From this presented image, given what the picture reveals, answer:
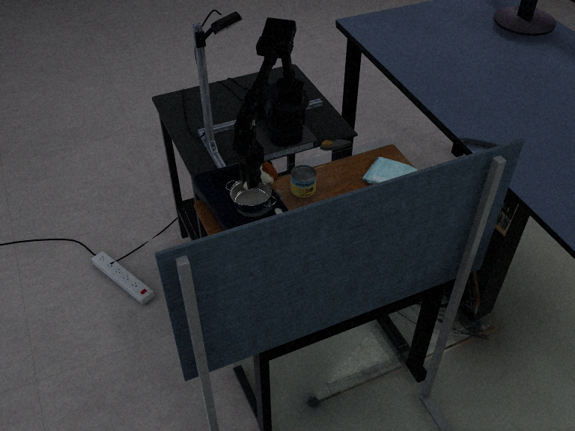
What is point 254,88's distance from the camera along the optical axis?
1.30m

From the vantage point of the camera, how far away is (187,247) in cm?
99.7

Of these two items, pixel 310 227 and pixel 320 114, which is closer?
pixel 310 227

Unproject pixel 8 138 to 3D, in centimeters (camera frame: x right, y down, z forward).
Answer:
(-132.8, -36.5, 282.8)

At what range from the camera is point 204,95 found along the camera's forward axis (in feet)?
5.19

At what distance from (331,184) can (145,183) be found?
1.27 meters

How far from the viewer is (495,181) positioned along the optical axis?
1218 mm

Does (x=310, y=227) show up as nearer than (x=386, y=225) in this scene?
Yes

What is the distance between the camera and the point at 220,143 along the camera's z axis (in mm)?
1752

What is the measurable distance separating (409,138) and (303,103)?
1.28m

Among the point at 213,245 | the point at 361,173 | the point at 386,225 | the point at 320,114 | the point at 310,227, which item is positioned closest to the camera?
the point at 213,245

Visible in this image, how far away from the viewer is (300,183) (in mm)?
1489

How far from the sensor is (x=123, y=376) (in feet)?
6.29

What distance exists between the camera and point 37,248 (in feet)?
7.61

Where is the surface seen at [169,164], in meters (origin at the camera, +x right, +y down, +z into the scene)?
(-0.415, -0.180, 2.090)

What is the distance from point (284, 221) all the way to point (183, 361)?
382 millimetres

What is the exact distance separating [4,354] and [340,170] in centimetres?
128.9
